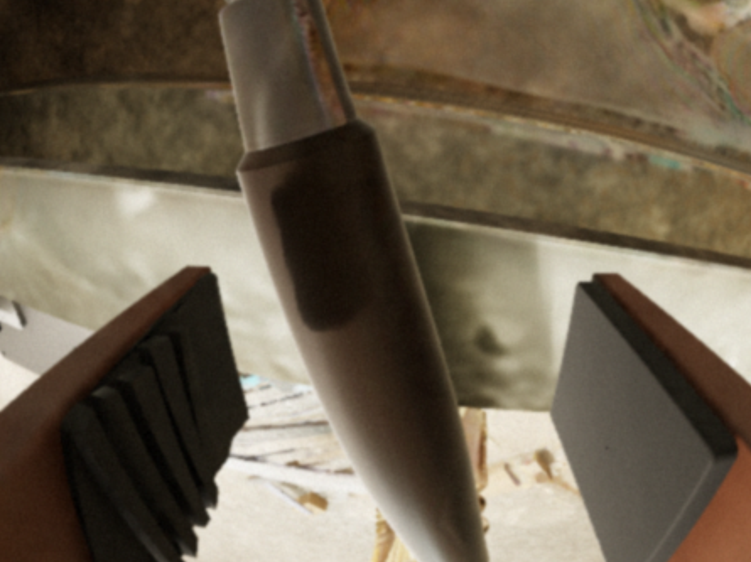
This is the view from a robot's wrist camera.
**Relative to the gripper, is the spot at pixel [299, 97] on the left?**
yes

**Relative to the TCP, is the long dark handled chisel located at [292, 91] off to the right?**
no

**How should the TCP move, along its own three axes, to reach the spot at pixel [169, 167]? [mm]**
103 mm left, 17 mm up and 107 mm forward

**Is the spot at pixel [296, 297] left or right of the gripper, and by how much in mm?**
18 mm left

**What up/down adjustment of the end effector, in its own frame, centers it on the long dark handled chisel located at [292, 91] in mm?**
38 mm up

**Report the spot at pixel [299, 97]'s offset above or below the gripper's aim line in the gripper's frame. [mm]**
38 mm up

